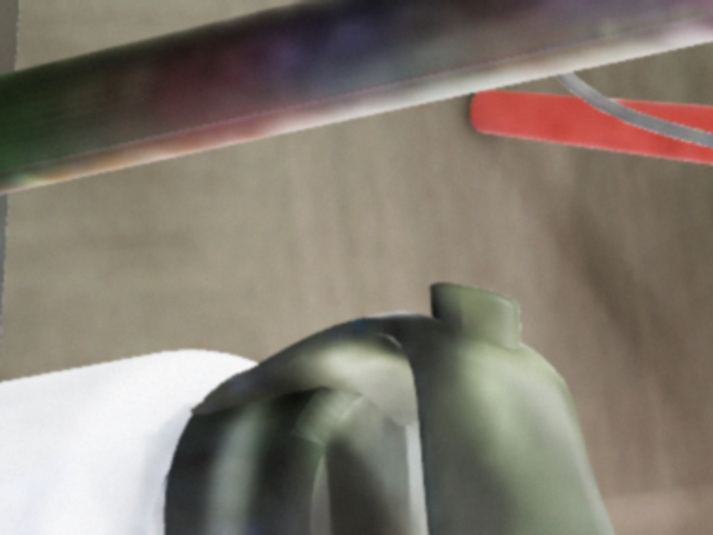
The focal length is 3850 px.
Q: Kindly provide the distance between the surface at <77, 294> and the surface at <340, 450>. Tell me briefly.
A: Looks like 4.8 feet.
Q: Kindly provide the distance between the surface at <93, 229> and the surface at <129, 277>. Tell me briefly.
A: Looks like 0.1 feet.
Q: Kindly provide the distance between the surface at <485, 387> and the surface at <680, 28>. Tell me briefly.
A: Looks like 0.4 feet.
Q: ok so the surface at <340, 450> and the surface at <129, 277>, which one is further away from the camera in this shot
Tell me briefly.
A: I'd go with the surface at <129, 277>.
